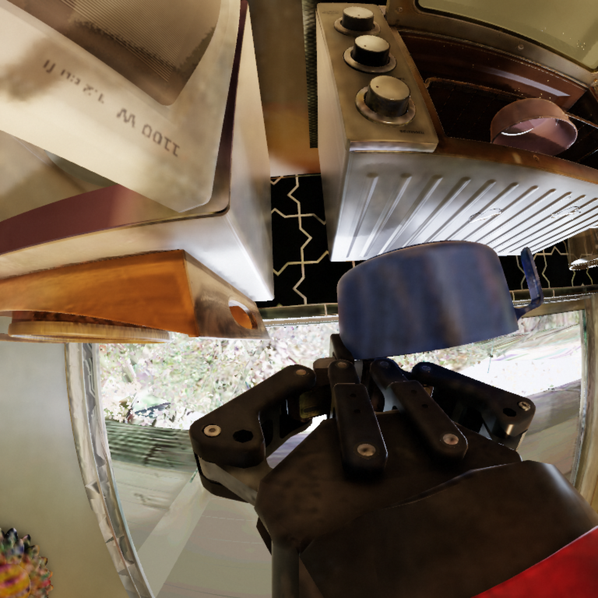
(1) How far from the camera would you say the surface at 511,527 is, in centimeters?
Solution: About 2.4 centimeters.
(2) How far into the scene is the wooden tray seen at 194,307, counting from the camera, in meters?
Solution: About 0.186 meters.
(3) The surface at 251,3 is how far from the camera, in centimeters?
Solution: About 22.0 centimeters.
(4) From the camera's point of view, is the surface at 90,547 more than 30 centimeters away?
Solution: Yes.
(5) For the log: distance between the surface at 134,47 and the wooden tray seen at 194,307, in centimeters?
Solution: About 15.8 centimeters.
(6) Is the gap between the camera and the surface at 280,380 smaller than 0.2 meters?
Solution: Yes.
